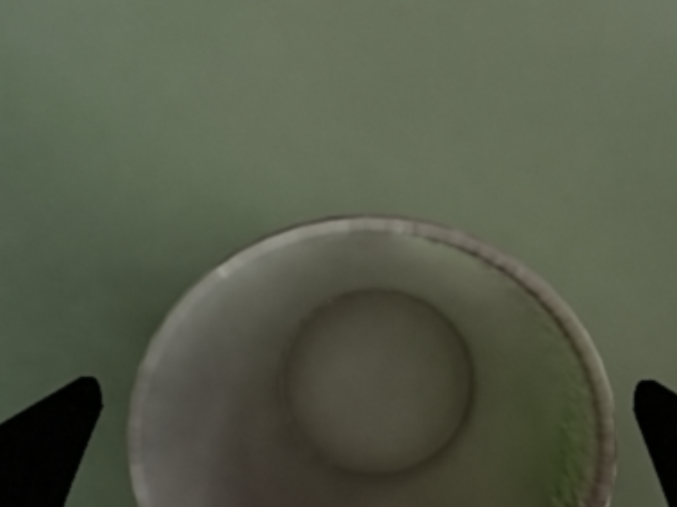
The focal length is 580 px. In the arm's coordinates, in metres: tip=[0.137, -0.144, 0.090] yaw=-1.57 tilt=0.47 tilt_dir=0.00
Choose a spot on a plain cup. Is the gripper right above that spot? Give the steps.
Plain cup: pixel (404, 463)
Spot straight below the gripper: (374, 345)
Error right in the image ≈ 0.008 m
Error up in the image ≈ -0.034 m
Image right, in the arm's axes = (cos(yaw), sin(yaw)) = (cos(-1.57), sin(-1.57)) = (0.001, -1.000)
Image up, in the arm's axes = (-sin(yaw), cos(yaw)) = (1.000, 0.001)
Move = error right × image right + error up × image up = 0.008 × (0.001, -1.000) + (-0.034) × (1.000, 0.001) = (-0.034, -0.008) m
Target = tip + move = (0.137, -0.144) + (-0.034, -0.008) = (0.103, -0.152) m
Distance to move = √((-0.034)² + (-0.008)²) = 0.035 m
Lined up (within 0.02 m)? 0.035 ≥ 0.02, so no
